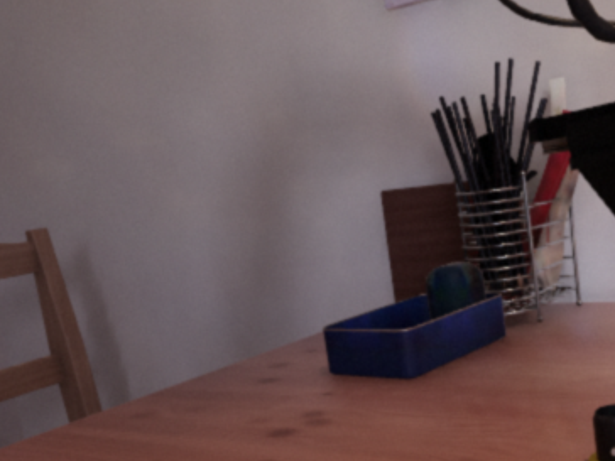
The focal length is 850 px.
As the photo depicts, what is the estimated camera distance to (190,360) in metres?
1.53

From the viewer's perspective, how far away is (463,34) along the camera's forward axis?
1.08 m

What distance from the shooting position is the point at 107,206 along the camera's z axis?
5.276 ft

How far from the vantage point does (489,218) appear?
92.3 centimetres

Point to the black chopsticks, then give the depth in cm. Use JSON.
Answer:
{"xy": [497, 119], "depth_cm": 91.1}

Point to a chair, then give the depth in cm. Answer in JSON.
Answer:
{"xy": [76, 384], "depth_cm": 138.2}

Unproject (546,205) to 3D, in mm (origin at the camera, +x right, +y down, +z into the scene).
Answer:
(275, -29, 951)

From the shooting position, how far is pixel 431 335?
773 mm

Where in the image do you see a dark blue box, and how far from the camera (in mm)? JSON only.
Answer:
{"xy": [352, 353], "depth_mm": 798}

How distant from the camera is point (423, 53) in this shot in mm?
1127

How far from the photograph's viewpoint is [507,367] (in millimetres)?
744

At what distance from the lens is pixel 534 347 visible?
2.635 feet
